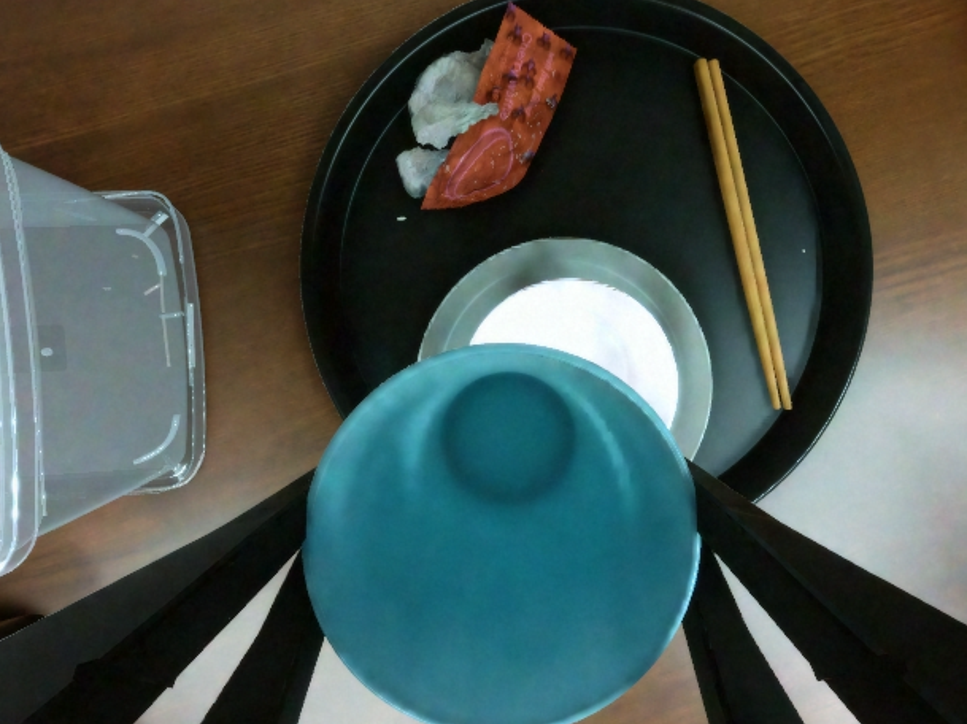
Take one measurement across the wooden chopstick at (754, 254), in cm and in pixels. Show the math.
Actual size ≈ 23.8 cm
Opposite edges: (712, 60), (788, 409)
Size in the image = √((788 − 712)² + (409 − 60)²) = 357 px
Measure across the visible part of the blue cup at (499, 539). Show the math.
Actual size ≈ 7.7 cm
Opposite edges: (305, 539), (699, 539)
Size in the image = 699 − 305 = 394 px
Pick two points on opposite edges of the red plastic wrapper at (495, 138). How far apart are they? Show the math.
Actual size ≈ 11.8 cm
Opposite edges: (467, 204), (545, 27)
Size in the image = √((545 − 467)² + (204 − 27)²) = 193 px
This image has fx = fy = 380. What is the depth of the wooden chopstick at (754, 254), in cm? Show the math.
Distance = focal length × actual size / size in the image = 380 × 23.8 / 357 = 25.3 cm
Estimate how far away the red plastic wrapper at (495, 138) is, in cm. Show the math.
Distance = focal length × actual size / size in the image = 380 × 11.8 / 193 = 23.2 cm
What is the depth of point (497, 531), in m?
0.14
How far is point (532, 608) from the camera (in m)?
0.10
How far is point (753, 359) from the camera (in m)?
0.26
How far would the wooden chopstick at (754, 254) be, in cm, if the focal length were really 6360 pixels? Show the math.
Distance = focal length × actual size / size in the image = 6360 × 23.8 / 357 = 424.0 cm
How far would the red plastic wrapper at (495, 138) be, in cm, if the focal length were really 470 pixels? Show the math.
Distance = focal length × actual size / size in the image = 470 × 11.8 / 193 = 28.7 cm
